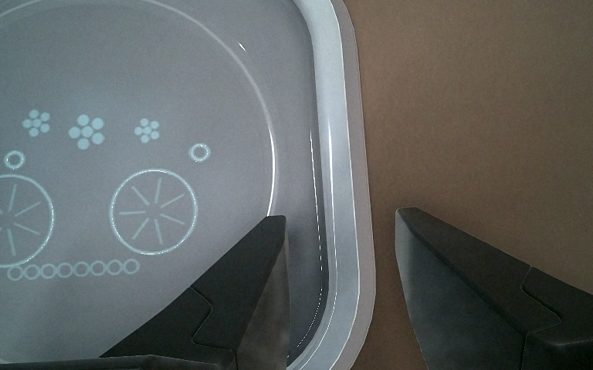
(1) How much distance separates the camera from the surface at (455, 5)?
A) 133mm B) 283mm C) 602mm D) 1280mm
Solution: A
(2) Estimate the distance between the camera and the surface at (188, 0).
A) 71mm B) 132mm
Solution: B
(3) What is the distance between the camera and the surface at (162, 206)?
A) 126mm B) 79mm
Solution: A
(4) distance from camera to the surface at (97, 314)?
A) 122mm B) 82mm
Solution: A
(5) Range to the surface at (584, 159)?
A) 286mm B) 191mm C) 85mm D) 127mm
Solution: D
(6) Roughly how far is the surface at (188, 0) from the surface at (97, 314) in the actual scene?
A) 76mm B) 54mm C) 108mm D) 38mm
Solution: A
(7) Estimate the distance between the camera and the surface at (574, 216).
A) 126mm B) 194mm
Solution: A
